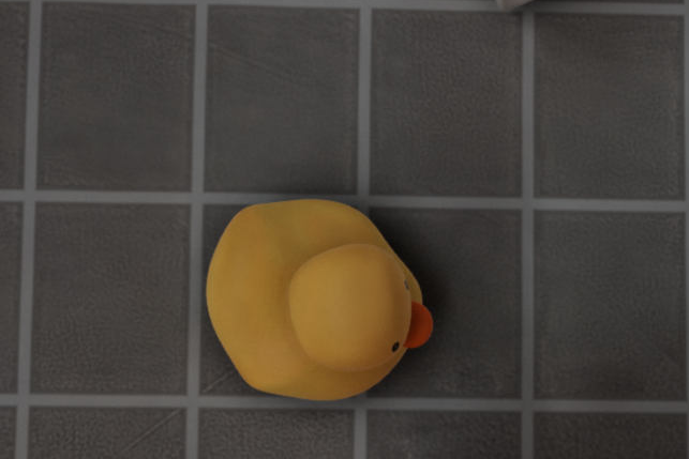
Question: How far is the yellow rubber duck from me, looking through this camera? Tell me briefly.
Answer: Roughly 43.2 centimeters.

Question: What gripper opening do I need for the yellow rubber duck? Tell me briefly.
Answer: Approximately 4.4 centimeters.

